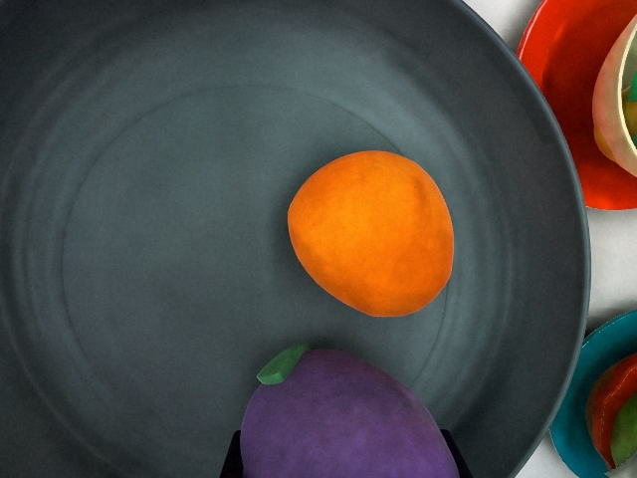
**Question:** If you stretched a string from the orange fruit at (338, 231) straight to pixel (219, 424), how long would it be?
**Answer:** 122 millimetres

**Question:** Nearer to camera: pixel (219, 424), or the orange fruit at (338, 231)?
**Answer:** The orange fruit at (338, 231)

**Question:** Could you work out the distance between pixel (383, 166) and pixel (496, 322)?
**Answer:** 94 millimetres

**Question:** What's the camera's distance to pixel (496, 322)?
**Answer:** 146 millimetres

